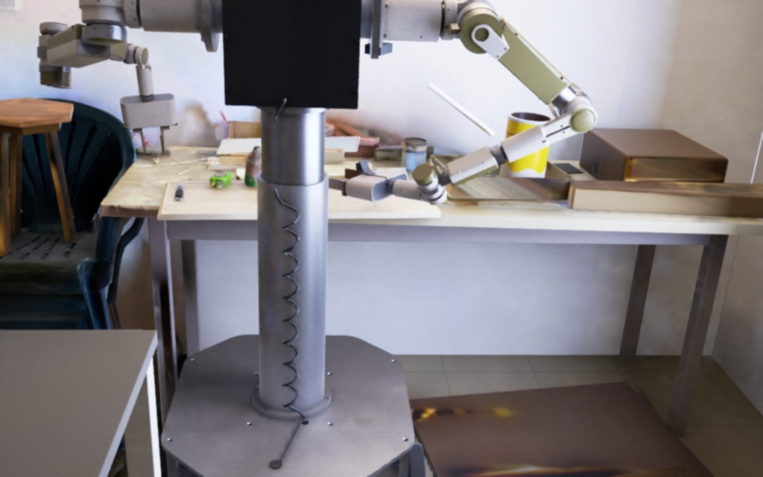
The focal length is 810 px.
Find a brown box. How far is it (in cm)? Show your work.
Location: (668, 164)
Edge pixels: (580, 153), (726, 157)
Span in pixels = √((726 - 580)² + (157 - 153)²) = 146 px
Actual span ≈ 43.8 cm
Depth = focal length · actual span / span in pixels = 810 · 43.8 / 146 = 243.0 cm
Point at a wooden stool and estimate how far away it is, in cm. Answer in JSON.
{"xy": [27, 122], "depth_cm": 212.3}
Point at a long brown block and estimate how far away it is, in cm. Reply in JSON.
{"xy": [622, 199], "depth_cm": 219.6}
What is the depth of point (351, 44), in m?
1.594
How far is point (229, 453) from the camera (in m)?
1.784
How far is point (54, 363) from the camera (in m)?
1.213
